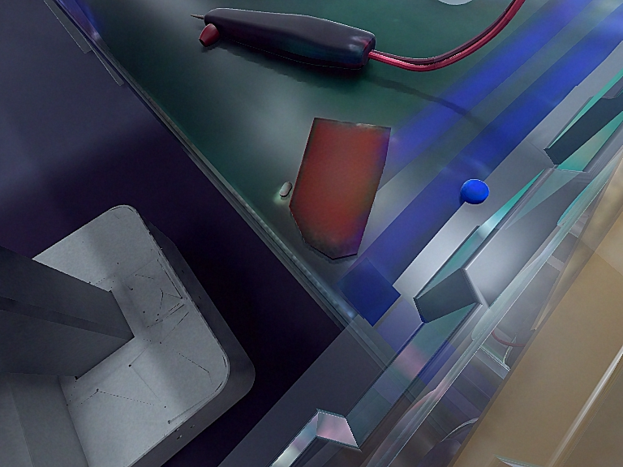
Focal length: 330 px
Measured in 3D, the distance from the surface at (139, 242) to the orange-red block near (338, 156) is 691 millimeters.
Straight-line distance, the surface at (234, 420) to the surface at (87, 169): 986 millimeters.
The distance between the lens and the surface at (87, 169) is 1163 millimeters.
Measured from the camera, the orange-red block near (338, 156) is 157 millimeters away.
The estimated depth of the surface at (164, 337) from the camera is 627 millimeters.
The direct distance between the surface at (208, 231) and the surface at (171, 352) works out to 457 millimeters.
Ranking the surface at (38, 55) and the surface at (208, 231) by depth, the farther comes out as the surface at (38, 55).
